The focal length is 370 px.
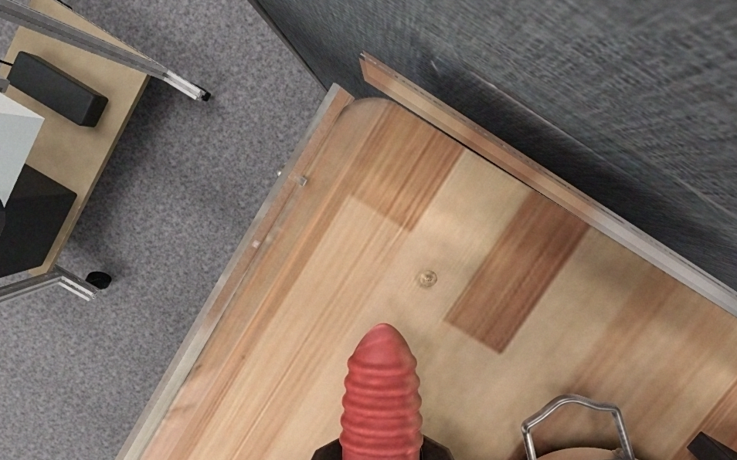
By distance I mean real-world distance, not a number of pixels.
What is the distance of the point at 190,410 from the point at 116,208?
2.501ft

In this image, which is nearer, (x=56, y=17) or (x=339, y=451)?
(x=339, y=451)

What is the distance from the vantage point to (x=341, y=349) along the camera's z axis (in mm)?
162

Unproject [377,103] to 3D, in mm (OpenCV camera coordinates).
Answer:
(4, -50, 143)

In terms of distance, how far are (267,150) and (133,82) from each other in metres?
0.25

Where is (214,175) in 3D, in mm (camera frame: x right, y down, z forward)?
(-309, -113, 759)

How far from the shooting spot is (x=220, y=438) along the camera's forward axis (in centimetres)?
17.3

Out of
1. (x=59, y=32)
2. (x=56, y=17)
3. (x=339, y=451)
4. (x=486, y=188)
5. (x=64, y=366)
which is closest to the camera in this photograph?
(x=339, y=451)

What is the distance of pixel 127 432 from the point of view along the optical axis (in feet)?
2.87

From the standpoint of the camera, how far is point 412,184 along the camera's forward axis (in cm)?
14.8

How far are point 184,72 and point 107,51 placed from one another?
8.12 inches

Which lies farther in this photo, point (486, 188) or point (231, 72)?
point (231, 72)

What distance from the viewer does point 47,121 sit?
669 millimetres

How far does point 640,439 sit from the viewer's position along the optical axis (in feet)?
0.53

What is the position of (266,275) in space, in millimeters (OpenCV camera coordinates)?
(-42, 18, 158)

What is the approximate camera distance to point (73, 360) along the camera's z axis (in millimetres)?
848

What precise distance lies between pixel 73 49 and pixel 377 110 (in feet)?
2.50

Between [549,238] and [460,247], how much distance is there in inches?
1.44

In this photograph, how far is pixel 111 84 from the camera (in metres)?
0.65

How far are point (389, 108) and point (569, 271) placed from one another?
0.328 feet

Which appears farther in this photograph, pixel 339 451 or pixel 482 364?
pixel 482 364

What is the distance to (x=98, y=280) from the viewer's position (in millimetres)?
770

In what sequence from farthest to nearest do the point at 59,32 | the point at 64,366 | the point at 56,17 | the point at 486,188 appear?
the point at 64,366 > the point at 56,17 > the point at 59,32 > the point at 486,188
